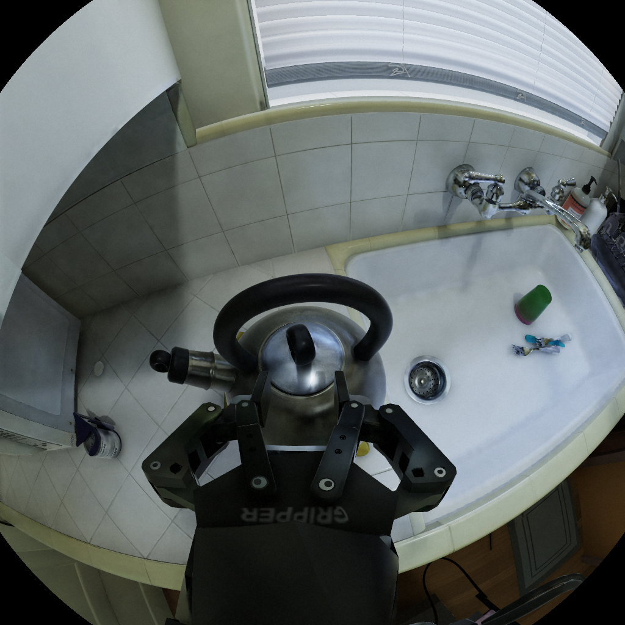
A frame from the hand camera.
> Forward distance along the tool axis, fingertips to the faucet spout located at (580,237)? Tell me briefly.
95 millimetres in the pointing direction.
> Forward distance along the tool axis, fingertips to the kettle lid located at (303,366)? Tell me briefly.
37 millimetres in the pointing direction.
> Forward distance along the tool axis, fingertips to the silver kettle located at (241,376)? Tell me briefly.
44 millimetres in the pointing direction.
> Forward distance along the tool axis, fingertips to the small container located at (91,439)? Tell me briefly.
53 millimetres in the pointing direction.
> Forward distance along the tool axis, fingertips to pixel (316,425)? Tell me briefly.
10 millimetres in the pointing direction.
> Forward distance along the tool axis, fingertips to pixel (359,209)? Tell me briefly.
304 millimetres in the pointing direction.
> For alignment with the small container located at (91,439), how much vertical motion in the tool frame does the gripper need? Answer in a sentence.
Moving 189 millimetres down aligns it.
> By how much should the gripper move forward to bring its tips level with pixel (240,198)? Tell me briefly.
Roughly 234 millimetres ahead of the tips.
